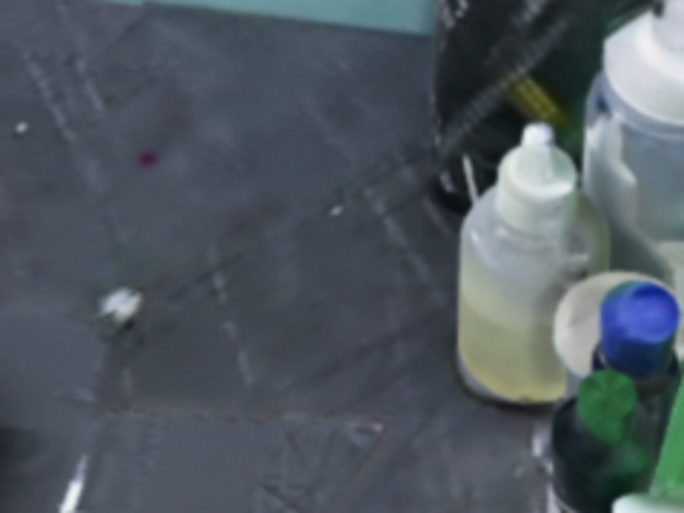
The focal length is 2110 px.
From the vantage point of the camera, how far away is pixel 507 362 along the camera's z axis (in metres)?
0.505

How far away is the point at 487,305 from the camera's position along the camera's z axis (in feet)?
1.617

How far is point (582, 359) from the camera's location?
466 mm

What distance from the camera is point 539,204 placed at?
0.470m

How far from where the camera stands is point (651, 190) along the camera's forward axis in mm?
482

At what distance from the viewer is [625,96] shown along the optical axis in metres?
0.467

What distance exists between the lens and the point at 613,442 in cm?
40.0

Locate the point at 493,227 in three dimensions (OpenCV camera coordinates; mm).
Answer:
(35, -7, 485)

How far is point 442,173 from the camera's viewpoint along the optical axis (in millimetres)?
547

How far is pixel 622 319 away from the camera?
42.1 centimetres
